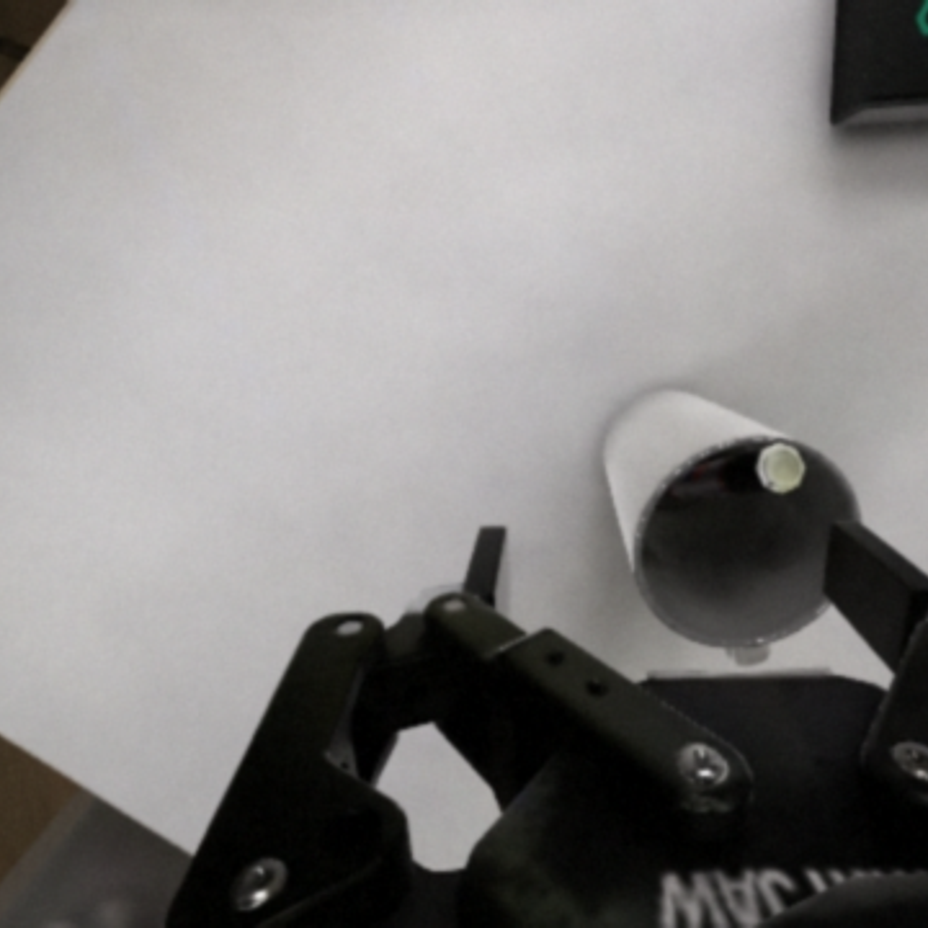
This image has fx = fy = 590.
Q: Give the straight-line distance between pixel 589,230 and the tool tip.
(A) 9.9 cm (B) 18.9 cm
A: B
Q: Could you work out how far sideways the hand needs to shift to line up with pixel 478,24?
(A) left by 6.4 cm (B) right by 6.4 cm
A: A
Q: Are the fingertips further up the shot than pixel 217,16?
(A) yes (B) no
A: B
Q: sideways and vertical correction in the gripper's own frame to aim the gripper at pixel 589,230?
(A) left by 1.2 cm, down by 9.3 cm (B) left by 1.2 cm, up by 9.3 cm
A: B
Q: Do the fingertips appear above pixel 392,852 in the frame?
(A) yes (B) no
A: A
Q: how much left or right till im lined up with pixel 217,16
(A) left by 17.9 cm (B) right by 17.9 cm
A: A
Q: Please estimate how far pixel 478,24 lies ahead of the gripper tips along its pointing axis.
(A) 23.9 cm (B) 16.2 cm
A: B
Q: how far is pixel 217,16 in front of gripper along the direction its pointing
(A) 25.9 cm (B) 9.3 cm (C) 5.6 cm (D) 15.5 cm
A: D
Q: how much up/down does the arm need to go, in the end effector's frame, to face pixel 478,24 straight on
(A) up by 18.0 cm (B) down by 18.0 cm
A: A
